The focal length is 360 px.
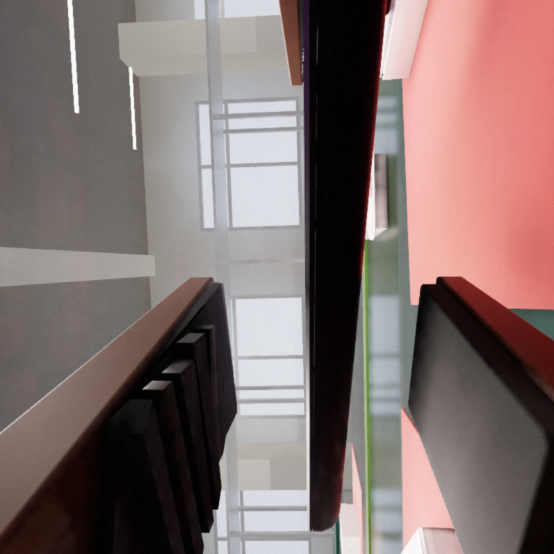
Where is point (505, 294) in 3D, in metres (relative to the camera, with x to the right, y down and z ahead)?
(0.145, 0.011, 0.218)

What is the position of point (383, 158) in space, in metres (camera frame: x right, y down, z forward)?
(0.180, -0.198, 0.599)

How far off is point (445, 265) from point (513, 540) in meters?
0.323

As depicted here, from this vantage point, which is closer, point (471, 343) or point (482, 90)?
point (471, 343)

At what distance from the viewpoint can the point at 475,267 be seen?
0.261m

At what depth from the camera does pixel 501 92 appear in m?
0.220

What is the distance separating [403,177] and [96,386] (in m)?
0.509

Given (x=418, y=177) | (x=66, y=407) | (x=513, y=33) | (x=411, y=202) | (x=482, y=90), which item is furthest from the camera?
(x=411, y=202)

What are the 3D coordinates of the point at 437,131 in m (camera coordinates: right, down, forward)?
(0.155, -0.140, 0.338)

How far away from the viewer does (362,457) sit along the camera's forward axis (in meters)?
1.041

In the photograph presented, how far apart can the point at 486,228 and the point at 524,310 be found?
68mm

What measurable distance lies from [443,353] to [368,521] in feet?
3.527

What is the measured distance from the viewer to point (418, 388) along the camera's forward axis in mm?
60

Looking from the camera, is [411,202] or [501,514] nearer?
[501,514]

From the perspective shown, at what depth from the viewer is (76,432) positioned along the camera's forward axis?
2.9 centimetres

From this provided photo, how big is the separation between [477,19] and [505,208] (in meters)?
0.145

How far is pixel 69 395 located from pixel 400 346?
53.5cm

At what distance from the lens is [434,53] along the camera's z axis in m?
0.343

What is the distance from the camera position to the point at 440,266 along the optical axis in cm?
33.7

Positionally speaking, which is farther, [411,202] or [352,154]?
[411,202]

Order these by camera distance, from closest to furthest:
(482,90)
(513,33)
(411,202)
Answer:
(513,33)
(482,90)
(411,202)

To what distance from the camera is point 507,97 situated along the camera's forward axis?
213 millimetres

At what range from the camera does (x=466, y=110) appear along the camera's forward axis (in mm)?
272
